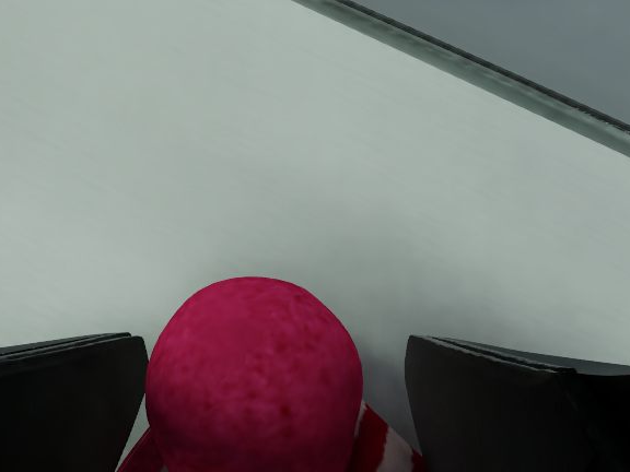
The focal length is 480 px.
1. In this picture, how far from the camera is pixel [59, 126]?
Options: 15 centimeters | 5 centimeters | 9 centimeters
15 centimeters
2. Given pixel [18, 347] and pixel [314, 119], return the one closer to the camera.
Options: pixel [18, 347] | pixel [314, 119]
pixel [18, 347]
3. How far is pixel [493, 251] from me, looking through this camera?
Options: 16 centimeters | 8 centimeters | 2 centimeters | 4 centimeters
16 centimeters
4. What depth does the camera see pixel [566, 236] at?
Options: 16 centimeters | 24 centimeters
16 centimeters
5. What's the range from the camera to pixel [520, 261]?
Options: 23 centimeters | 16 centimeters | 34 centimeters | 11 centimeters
16 centimeters
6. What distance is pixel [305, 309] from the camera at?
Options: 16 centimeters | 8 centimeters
8 centimeters
